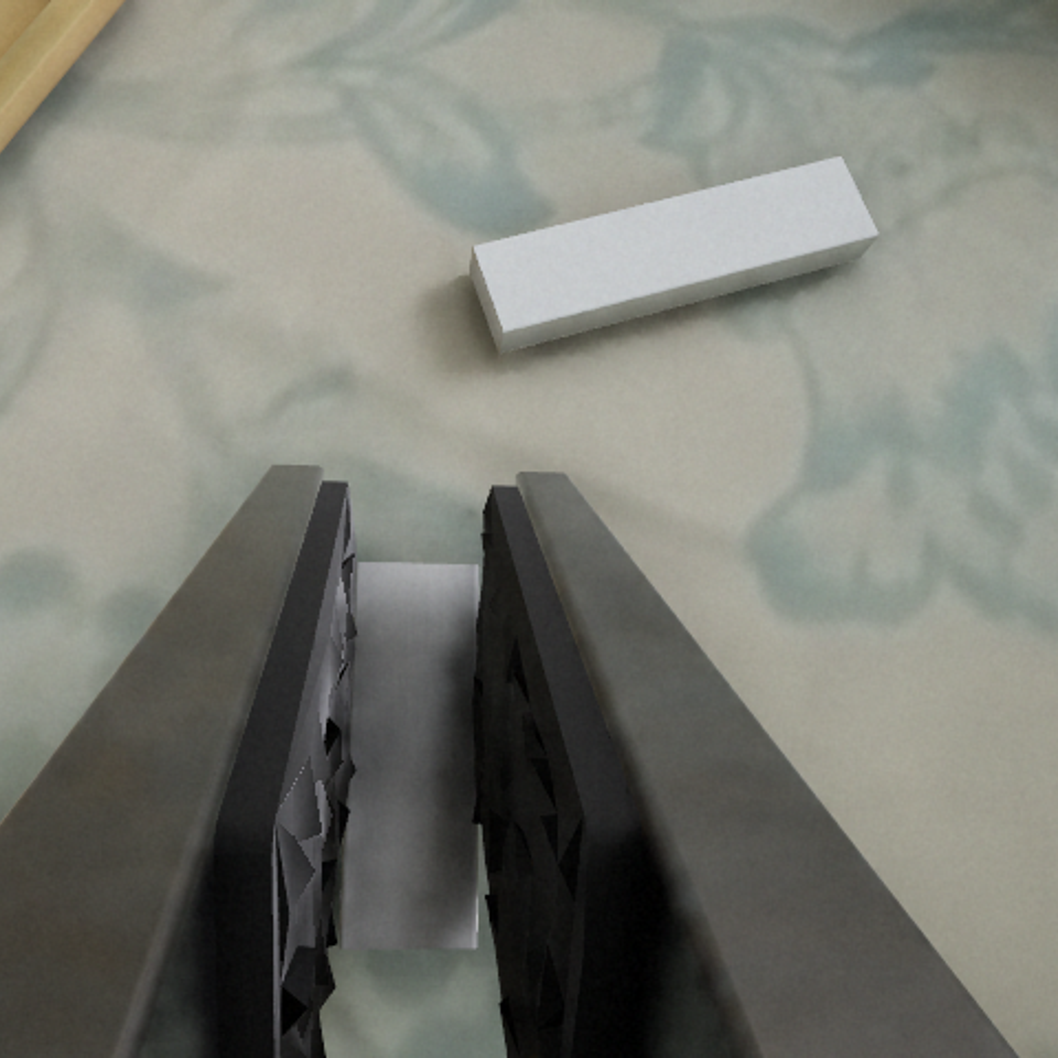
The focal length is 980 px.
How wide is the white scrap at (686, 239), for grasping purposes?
Best guess: 11 mm.
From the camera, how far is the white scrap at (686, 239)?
Somewhere near 103 mm.
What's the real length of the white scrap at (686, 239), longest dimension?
That's around 44 mm.
